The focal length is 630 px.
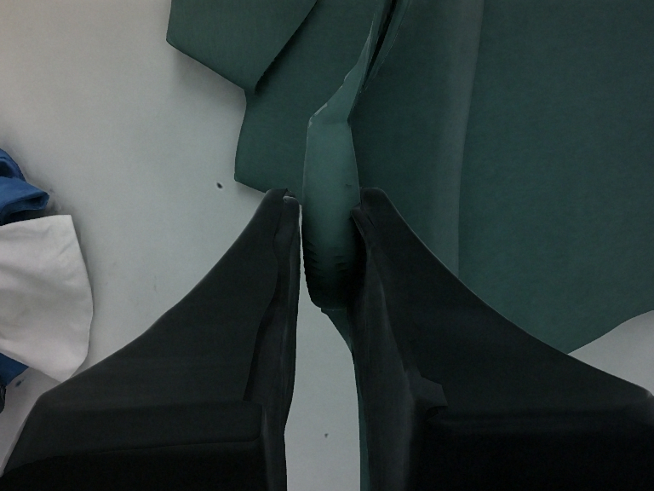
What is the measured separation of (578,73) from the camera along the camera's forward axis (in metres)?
0.229

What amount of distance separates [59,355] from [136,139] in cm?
19.3

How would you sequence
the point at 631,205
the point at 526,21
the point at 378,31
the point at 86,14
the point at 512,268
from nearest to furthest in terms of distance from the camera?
1. the point at 378,31
2. the point at 526,21
3. the point at 512,268
4. the point at 631,205
5. the point at 86,14

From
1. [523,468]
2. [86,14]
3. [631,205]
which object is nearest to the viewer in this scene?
[523,468]

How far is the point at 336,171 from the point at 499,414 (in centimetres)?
6.1

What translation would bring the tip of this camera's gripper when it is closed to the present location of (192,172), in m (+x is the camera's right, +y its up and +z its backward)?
(-0.091, 0.045, -0.298)

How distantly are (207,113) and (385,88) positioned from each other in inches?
11.51

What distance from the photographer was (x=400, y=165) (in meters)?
0.141

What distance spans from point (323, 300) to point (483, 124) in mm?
126

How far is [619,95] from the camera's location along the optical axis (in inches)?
9.62

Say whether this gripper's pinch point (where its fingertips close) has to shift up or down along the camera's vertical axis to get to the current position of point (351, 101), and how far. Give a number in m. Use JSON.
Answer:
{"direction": "up", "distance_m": 0.022}

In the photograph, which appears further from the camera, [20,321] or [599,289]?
[20,321]

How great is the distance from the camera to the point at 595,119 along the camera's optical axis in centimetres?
24.0

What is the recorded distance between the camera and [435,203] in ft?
0.558

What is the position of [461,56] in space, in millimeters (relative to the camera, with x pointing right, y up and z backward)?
(35, 49, -164)

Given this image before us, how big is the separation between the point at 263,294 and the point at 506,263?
0.182 m

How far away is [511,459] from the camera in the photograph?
52mm

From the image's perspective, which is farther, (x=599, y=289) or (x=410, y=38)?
(x=599, y=289)

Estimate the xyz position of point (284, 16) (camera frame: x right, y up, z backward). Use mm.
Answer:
(-23, 127, -350)

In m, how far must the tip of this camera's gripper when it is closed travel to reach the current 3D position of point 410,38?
0.040

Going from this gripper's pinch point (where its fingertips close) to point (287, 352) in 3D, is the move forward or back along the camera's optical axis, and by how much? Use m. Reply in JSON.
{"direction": "back", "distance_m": 0.025}

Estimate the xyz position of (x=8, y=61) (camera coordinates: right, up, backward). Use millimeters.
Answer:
(-233, 134, -459)

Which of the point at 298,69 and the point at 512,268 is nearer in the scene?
the point at 512,268

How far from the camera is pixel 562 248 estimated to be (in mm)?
252

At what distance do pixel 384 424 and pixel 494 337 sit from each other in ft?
0.061

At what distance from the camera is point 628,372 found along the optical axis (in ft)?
1.099

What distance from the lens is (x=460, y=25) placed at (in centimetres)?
15.2
